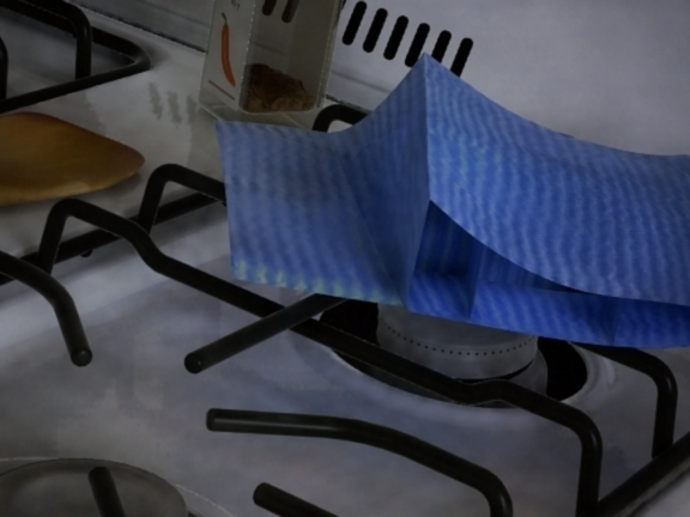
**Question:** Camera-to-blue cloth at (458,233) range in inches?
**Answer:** Looks like 29.9 in.

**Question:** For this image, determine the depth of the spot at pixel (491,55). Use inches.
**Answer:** It's 38.1 in away.

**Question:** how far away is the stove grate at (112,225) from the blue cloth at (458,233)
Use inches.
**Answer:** My estimate is 4.6 in.

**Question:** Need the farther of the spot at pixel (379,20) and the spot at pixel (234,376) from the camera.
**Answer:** The spot at pixel (379,20) is farther.

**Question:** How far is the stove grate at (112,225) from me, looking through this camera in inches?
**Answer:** I'd say 29.9 in.

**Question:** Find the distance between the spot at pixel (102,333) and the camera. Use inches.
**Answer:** I'd estimate 31.4 in.

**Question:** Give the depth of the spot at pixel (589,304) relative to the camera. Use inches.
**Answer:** That's 29.9 in.

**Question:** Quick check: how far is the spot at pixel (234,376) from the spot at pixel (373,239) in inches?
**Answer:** Straight line: 2.7 in.

